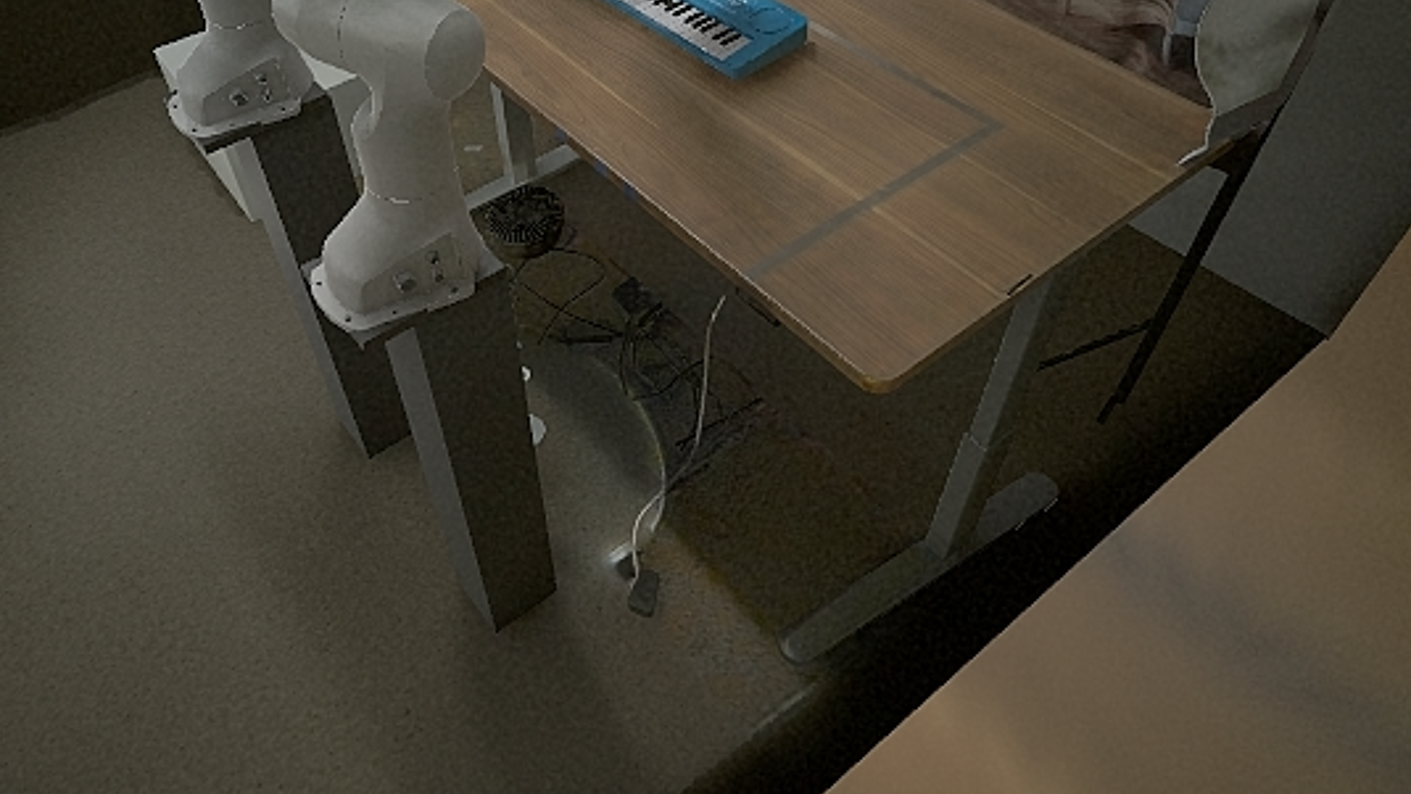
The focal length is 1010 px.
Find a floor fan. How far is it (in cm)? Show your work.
Location: (536, 225)
Opposite edges: (485, 221), (564, 221)
Apparent size = 564 − 485 = 79 px
Real size ≈ 20.2 cm
Depth = focal length × real size ÷ apparent size = 1010 × 20.2 ÷ 79 = 258.3 cm
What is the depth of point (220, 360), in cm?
238.3
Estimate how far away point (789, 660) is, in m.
1.791
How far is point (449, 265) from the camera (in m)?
1.240
